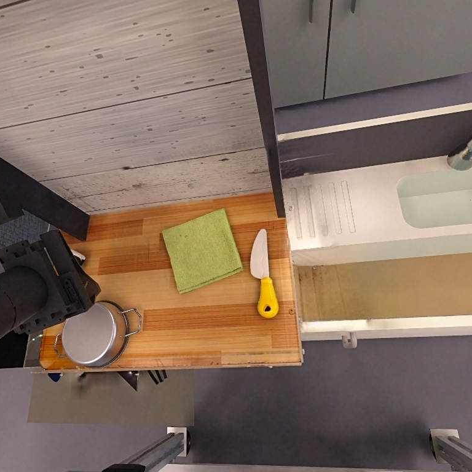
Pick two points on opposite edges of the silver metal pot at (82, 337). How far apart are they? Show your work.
Physical size ≈ 9.5 cm
Edges: (86, 367), (108, 301)
Apparent size = √((108 − 86)² + (367 − 301)²) = 70 px
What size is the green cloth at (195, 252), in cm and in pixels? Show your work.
Physical size ≈ 10.3 cm
Edges: (170, 261), (234, 240)
Apparent size = √((234 − 170)² + (261 − 240)²) = 67 px
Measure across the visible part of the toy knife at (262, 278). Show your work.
Physical size ≈ 11.6 cm
Edges: (256, 237), (269, 317)
Apparent size = √((269 − 256)² + (317 − 237)²) = 81 px
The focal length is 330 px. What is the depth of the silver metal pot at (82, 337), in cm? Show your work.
Depth = focal length × physical size ÷ apparent size = 330 × 9.5 ÷ 70 = 44.8 cm
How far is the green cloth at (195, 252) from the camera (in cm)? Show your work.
Depth = focal length × physical size ÷ apparent size = 330 × 10.3 ÷ 67 = 50.7 cm
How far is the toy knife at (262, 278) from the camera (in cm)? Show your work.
Depth = focal length × physical size ÷ apparent size = 330 × 11.6 ÷ 81 = 47.3 cm
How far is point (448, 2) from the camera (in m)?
0.800
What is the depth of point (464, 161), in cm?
41.6
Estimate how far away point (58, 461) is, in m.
0.959
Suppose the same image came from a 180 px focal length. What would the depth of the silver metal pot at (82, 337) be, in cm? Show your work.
Depth = focal length × physical size ÷ apparent size = 180 × 9.5 ÷ 70 = 24.4 cm
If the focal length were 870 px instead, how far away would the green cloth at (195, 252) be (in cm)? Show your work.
Depth = focal length × physical size ÷ apparent size = 870 × 10.3 ÷ 67 = 133.7 cm
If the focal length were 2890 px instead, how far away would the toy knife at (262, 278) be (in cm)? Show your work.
Depth = focal length × physical size ÷ apparent size = 2890 × 11.6 ÷ 81 = 413.9 cm
